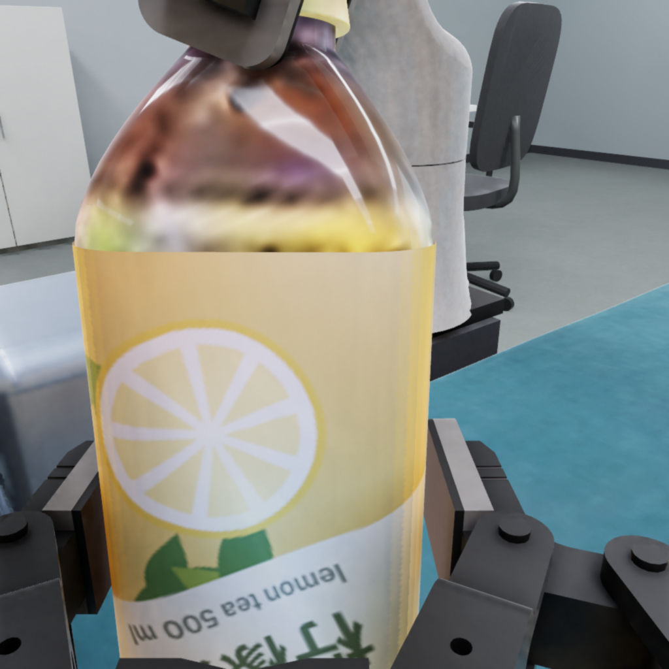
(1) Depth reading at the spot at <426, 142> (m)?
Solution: 0.485
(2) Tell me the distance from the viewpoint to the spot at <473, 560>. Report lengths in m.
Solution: 0.091
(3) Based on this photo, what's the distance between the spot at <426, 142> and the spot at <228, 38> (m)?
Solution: 0.419
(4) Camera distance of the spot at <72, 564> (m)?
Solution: 0.105
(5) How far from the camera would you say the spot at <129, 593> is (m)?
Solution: 0.109
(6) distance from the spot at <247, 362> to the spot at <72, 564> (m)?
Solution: 0.048
